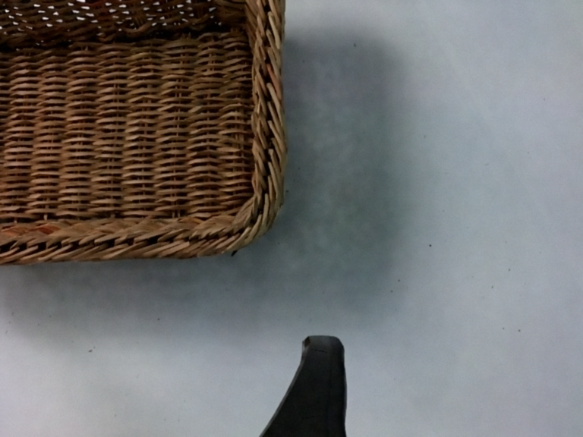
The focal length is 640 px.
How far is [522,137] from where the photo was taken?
1.322 feet

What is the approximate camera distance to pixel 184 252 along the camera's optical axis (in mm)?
364

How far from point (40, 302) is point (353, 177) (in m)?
0.24

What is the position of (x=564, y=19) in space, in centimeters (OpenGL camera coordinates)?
(17.6, 12.9, -41.1)

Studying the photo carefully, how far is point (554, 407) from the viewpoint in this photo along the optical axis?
372mm

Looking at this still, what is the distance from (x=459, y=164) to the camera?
16.08 inches

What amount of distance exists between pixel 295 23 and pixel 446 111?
12.4 centimetres

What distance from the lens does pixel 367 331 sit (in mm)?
402

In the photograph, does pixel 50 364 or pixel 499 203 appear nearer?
pixel 499 203

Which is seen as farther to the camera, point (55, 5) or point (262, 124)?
point (55, 5)

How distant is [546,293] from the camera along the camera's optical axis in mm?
384

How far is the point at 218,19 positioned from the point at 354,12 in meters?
0.10

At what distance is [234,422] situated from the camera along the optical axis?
16.12 inches

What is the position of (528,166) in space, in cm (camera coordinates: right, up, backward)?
(14.9, 3.3, -39.9)

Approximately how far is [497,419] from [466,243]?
0.11m

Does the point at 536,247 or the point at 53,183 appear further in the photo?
the point at 53,183

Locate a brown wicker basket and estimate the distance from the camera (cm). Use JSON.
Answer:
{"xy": [266, 44], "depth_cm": 38.6}

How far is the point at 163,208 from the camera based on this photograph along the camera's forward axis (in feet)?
1.40
